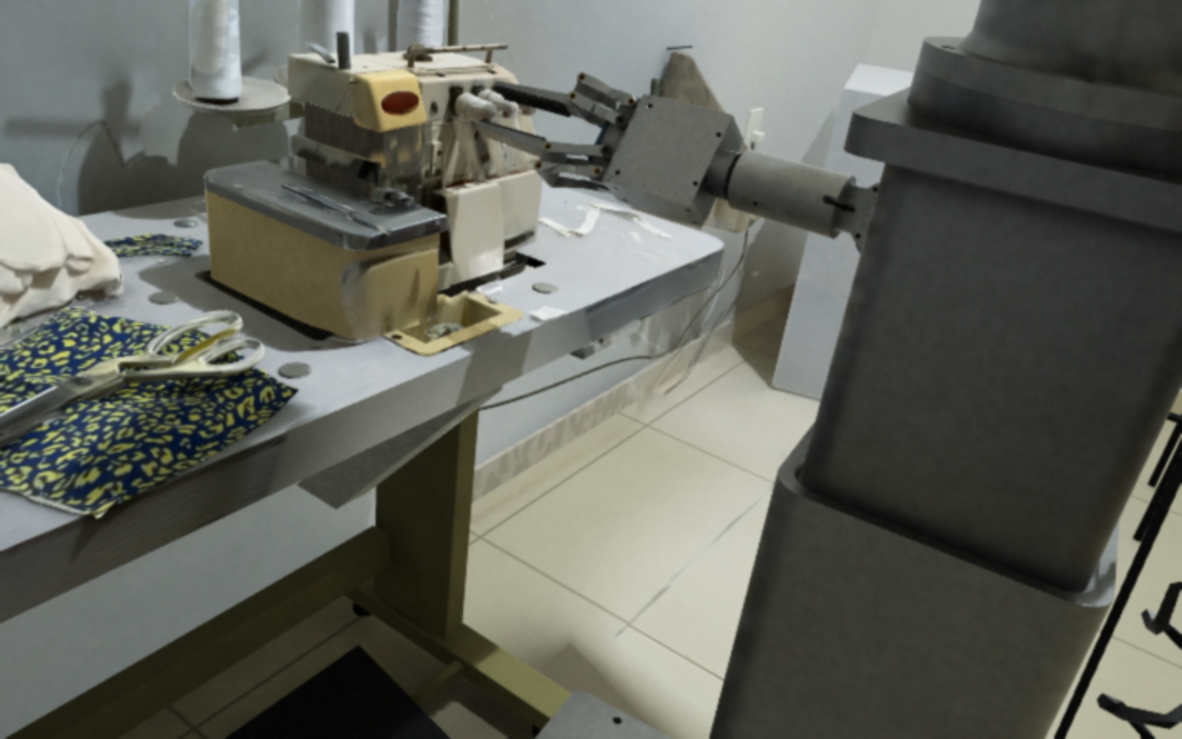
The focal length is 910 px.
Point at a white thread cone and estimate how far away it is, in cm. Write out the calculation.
Position in the image: (205, 65)
Edge pixels: (189, 52), (239, 52)
Span in the image = 239 - 189 = 50 px
True span ≈ 4.9 cm
Depth = focal length * true span / span in the image = 910 * 4.9 / 50 = 89.2 cm
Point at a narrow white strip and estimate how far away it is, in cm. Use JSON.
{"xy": [594, 211], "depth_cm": 119.3}
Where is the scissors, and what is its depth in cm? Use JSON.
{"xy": [36, 408], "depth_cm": 59.8}
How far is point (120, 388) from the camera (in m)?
0.650
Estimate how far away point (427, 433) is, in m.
0.919
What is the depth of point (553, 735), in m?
0.959
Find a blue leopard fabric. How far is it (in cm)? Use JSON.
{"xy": [120, 248], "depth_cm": 88.9}
